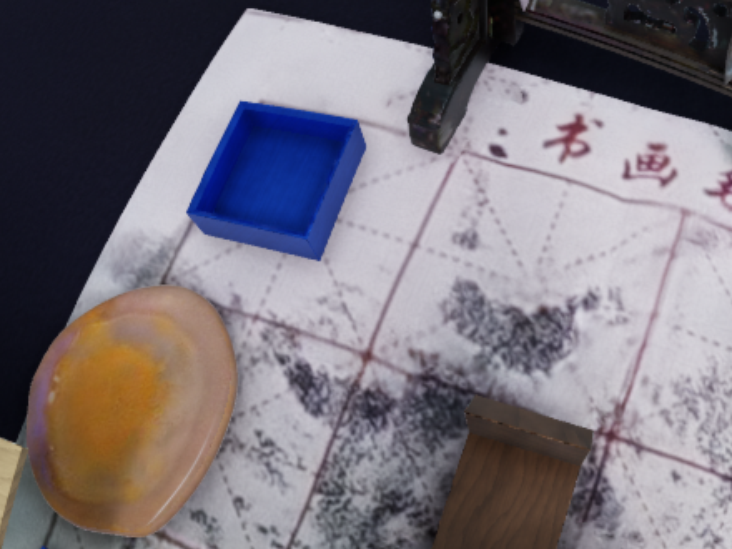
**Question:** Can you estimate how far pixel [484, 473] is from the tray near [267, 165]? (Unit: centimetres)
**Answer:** about 16.7 cm

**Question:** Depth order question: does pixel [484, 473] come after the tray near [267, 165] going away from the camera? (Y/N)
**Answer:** N

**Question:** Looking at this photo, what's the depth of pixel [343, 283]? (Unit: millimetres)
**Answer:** about 309 mm

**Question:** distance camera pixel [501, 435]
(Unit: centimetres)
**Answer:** about 24.2 cm

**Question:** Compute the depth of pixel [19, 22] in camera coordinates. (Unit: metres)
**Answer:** about 0.432 m

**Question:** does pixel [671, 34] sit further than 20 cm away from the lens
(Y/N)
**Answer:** Y

